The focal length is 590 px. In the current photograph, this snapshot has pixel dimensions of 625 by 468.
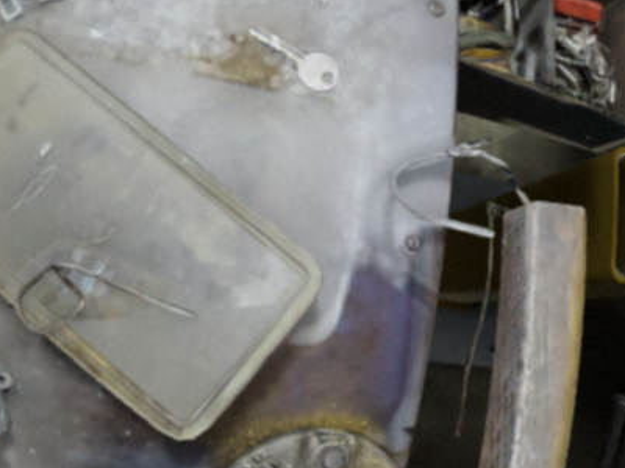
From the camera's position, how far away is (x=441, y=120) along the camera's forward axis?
31.7 centimetres

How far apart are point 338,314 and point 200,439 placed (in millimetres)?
92

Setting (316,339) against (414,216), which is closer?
(414,216)

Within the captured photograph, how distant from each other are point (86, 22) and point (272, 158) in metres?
0.126

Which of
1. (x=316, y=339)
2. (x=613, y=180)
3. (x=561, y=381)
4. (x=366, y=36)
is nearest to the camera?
(x=561, y=381)

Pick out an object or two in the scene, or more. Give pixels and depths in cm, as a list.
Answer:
- flat box (89, 181): 24.2 cm

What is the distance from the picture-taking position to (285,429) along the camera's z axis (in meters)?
0.282

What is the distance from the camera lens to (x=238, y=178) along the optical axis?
291 millimetres

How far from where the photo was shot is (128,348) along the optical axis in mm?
237

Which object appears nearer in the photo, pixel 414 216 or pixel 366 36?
pixel 414 216

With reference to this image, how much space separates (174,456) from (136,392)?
0.054m

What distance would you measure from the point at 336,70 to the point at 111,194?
0.138m

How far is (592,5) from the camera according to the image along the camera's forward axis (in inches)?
19.04

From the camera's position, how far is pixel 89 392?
10.44 inches

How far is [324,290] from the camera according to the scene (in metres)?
0.293

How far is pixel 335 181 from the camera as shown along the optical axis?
301 millimetres

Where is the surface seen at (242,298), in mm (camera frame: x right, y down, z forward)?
(-29, 28, 249)

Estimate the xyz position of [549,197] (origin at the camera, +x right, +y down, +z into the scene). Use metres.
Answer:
(0.332, -0.045, 0.776)
